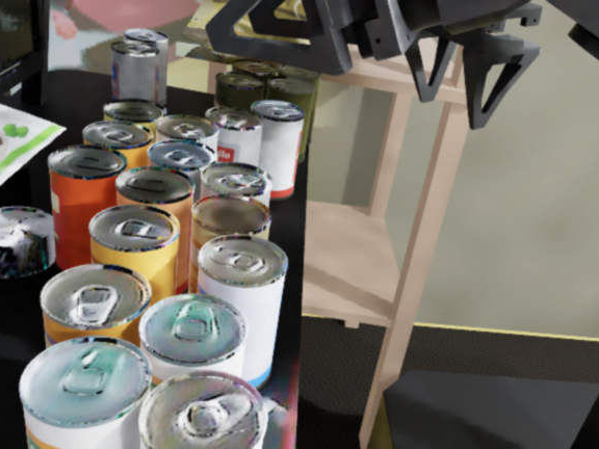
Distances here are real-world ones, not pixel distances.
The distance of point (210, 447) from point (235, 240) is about 15.9 centimetres.
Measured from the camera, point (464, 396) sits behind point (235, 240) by 71.0 centimetres.
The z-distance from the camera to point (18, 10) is 63.1 centimetres.
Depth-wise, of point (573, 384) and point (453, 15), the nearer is point (453, 15).
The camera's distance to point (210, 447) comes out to 24.8 centimetres.
